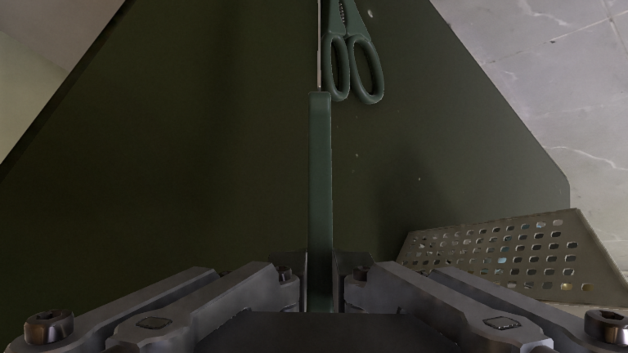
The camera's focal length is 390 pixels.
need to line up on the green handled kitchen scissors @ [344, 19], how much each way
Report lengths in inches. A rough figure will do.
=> right 1 inch; up 6 inches
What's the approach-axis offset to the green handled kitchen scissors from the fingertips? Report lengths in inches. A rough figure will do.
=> 7 inches
